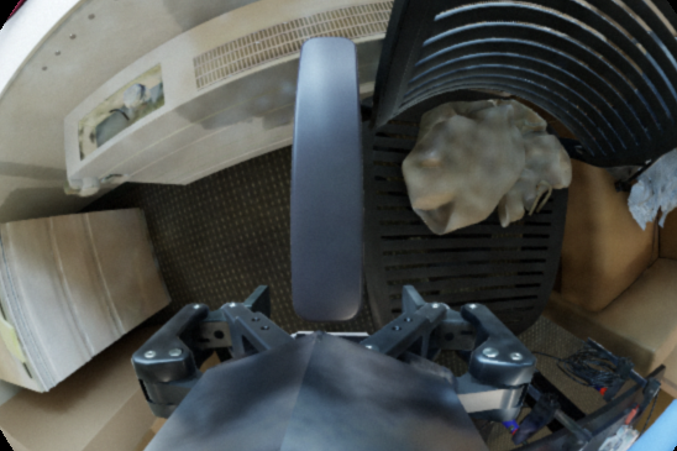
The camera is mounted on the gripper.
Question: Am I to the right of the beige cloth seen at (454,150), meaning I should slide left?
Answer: No

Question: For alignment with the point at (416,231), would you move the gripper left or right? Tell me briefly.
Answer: I'm going with right.

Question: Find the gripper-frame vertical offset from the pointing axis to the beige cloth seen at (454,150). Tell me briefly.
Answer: Jog 143 millimetres up.

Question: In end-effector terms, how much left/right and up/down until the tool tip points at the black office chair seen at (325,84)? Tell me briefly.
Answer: Just 9 millimetres left and 156 millimetres up.

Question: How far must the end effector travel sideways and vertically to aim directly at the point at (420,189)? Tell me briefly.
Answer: It needs 123 millimetres right and 83 millimetres up.

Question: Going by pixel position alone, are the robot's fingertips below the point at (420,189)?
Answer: Yes.

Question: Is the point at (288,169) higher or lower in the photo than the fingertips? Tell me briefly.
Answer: In the photo, the point at (288,169) appears higher than the fingertips.

